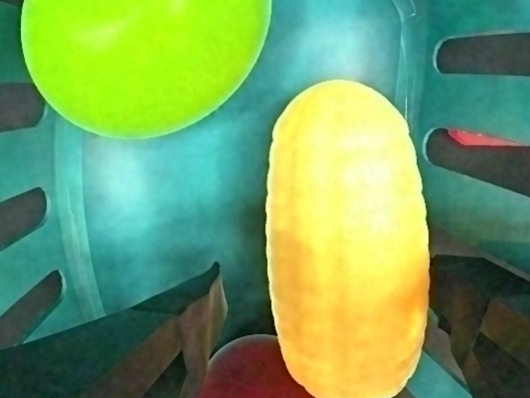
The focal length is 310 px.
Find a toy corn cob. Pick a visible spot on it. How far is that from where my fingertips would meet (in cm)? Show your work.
Where the fingertips would meet: at (325, 278), depth ≈ 8.0 cm
Toy corn cob: at (343, 220), depth ≈ 5.4 cm
Forward = object depth - fingertip depth = 5.4 - 8.0 = -2.6 cm
Right of the fingertips ≈ 0.2 cm
Down from the fingertips ≈ -1.9 cm
Straight-line distance = sqrt(forward^2 + right^2 + down^2) = sqrt((-2.6)^2 + 0.2^2 + (-1.9)^2) = 3.2 cm
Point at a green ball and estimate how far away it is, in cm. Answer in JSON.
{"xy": [143, 30], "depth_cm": 3.5}
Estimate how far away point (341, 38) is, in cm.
8.6
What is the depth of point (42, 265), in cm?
6.7
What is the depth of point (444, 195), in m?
0.090
